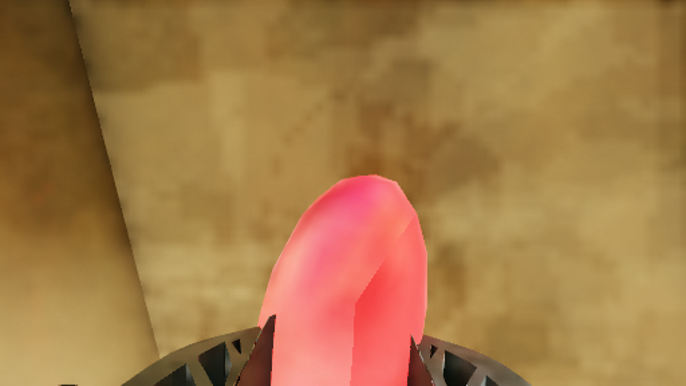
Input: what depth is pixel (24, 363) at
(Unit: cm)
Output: 13.8 cm
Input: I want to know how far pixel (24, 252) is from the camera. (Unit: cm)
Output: 14.2 cm
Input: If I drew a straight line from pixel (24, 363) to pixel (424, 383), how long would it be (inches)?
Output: 5.6 in
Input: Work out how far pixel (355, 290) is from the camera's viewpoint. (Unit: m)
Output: 0.089 m
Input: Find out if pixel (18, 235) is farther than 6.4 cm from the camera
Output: Yes
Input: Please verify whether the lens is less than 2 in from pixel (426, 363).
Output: No
